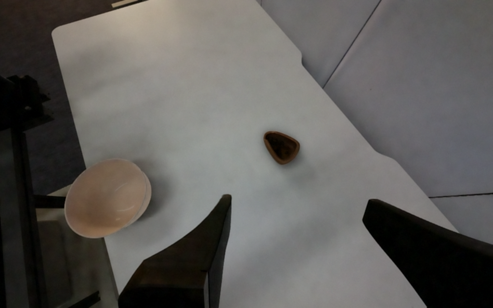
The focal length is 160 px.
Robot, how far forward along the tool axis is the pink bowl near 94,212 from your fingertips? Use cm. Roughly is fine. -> Approx. 18 cm.
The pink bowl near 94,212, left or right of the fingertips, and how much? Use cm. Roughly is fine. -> Around 36 cm to the left.
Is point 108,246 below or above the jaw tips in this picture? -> In the picture, point 108,246 is below the jaw tips.
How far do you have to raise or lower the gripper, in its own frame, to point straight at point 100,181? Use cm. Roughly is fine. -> In the gripper's frame, the vertical correction needed to align with point 100,181 is 10 cm down.
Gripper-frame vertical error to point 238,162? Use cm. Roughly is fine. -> The gripper's vertical error to point 238,162, expressed in its own frame, is 8 cm down.
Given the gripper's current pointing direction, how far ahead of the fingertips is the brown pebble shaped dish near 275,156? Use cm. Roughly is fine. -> 27 cm more.
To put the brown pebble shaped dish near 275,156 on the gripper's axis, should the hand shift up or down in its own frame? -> In the gripper's frame, pointing straight at the brown pebble shaped dish near 275,156 requires the gripper to move down.
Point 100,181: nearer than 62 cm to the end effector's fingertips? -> Yes
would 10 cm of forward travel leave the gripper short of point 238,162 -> Yes
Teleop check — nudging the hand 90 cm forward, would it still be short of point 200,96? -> No
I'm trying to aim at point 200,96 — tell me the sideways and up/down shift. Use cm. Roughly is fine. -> It needs 17 cm to the left and 8 cm up.
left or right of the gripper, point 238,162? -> Confirmed: left.
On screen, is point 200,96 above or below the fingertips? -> Point 200,96 appears above the fingertips in the camera image.
